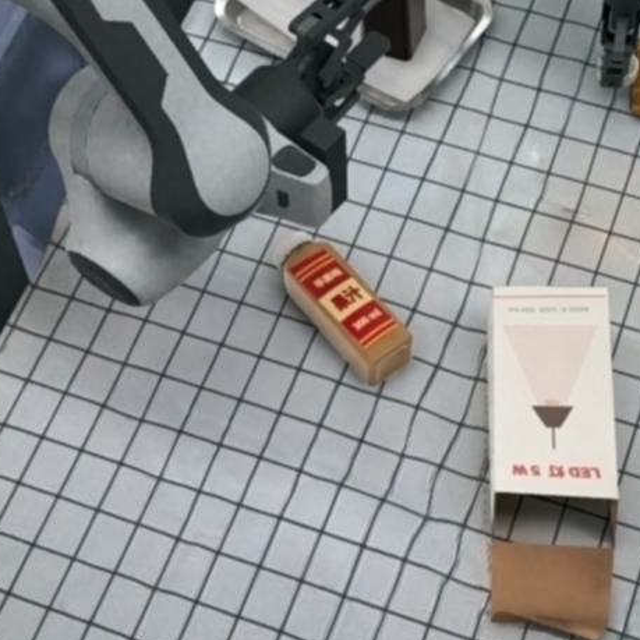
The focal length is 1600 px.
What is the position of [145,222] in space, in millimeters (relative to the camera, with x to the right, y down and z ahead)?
(-129, -72, 1188)

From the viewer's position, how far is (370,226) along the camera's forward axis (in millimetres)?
1531

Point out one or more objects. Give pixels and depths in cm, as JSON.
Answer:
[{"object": "white lamp box", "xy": [572, 458], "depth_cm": 130.8}, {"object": "light brown drink bottle", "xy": [306, 271], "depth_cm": 144.7}]

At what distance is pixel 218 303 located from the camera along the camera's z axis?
149.2 centimetres

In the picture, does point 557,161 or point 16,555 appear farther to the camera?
point 557,161

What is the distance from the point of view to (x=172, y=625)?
52.54 inches

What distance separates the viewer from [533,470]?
1303mm

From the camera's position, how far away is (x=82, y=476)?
140.7 centimetres

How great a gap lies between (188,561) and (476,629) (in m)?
0.249

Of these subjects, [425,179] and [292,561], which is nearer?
[292,561]

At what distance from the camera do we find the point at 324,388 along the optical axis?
56.79 inches

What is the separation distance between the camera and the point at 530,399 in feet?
4.382

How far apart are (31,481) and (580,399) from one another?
1.583ft

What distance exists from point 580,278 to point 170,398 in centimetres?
39.7

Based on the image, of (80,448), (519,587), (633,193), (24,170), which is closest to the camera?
(519,587)

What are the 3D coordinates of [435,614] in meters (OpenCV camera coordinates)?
(0.096, 0.245, 1.331)

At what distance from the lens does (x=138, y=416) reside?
4.708 ft

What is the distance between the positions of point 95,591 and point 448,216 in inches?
19.21
